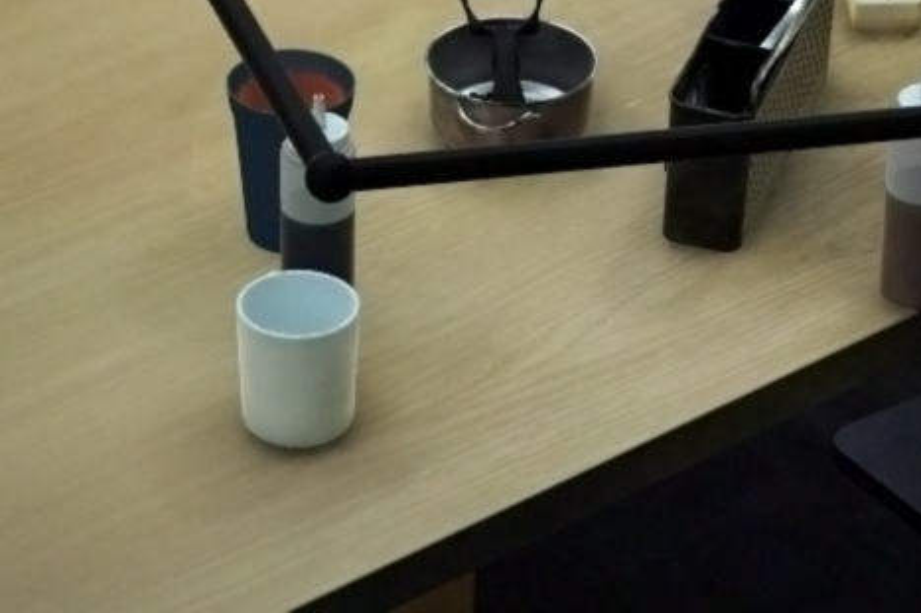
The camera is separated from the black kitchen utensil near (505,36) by 3.72 meters.
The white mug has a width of 0.07 meters.
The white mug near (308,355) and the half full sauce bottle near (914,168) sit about 0.43 meters from each other.
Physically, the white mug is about 0.11 meters in length.
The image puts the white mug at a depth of 3.34 meters.
